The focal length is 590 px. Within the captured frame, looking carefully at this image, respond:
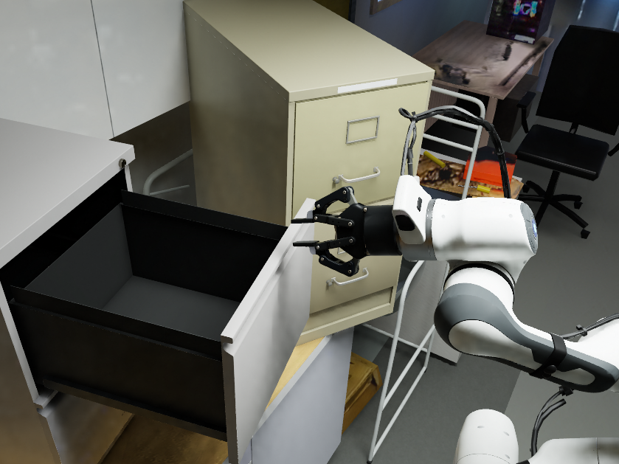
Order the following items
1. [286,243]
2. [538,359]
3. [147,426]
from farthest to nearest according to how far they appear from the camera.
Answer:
[147,426]
[286,243]
[538,359]

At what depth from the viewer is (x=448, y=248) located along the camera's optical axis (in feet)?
2.623

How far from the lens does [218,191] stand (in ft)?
6.044

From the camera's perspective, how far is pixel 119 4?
151.7 centimetres

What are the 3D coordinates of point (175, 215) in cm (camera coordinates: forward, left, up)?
(119.4, 26.6, 3.2)

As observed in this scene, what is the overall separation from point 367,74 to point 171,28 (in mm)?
694

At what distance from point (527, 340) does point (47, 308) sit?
2.388 ft

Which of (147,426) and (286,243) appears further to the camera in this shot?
(147,426)

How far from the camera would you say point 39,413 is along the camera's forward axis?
1092 millimetres

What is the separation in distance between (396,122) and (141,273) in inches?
26.69

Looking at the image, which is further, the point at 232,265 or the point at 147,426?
the point at 147,426

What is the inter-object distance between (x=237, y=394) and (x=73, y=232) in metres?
0.686

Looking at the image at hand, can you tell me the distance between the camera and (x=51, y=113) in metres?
1.452

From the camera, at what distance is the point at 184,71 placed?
5.934 ft

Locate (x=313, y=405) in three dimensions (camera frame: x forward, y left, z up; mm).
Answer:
(1882, -15, -551)

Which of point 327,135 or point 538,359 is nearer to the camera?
point 538,359

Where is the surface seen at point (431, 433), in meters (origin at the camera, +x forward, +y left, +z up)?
(2.528, -0.525, -0.868)

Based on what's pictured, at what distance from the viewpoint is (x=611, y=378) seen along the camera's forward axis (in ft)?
2.522

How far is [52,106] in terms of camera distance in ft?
4.748

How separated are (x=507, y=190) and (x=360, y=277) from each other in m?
0.665

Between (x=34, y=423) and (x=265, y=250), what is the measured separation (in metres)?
0.534

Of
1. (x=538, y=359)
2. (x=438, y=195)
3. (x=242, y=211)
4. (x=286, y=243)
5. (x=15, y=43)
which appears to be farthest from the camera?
(x=438, y=195)

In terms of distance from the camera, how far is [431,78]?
1.363 metres
